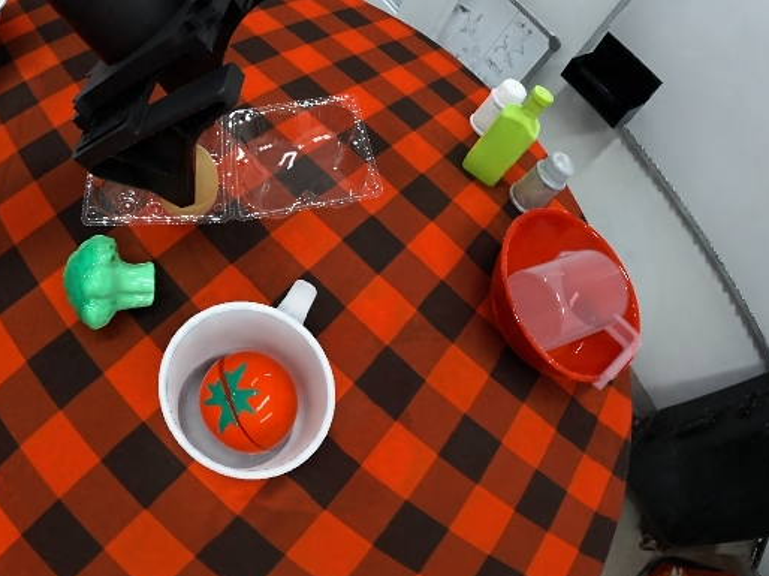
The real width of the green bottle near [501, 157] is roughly 1.7 inches.
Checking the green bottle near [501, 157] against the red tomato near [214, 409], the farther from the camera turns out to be the green bottle.
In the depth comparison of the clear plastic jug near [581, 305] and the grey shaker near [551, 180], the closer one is the clear plastic jug.
